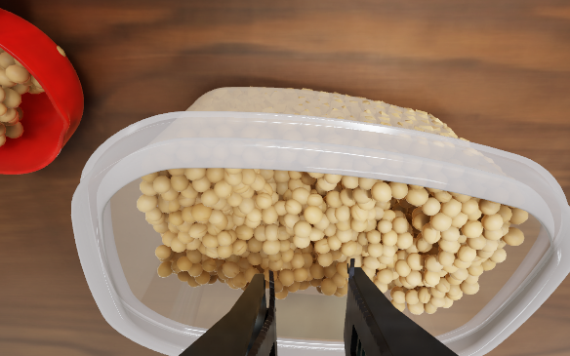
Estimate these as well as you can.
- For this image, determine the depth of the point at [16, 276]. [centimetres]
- 25 centimetres.
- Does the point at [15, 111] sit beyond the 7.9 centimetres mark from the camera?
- Yep.
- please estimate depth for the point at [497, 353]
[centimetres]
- 31 centimetres.
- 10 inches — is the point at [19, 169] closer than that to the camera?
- Yep.
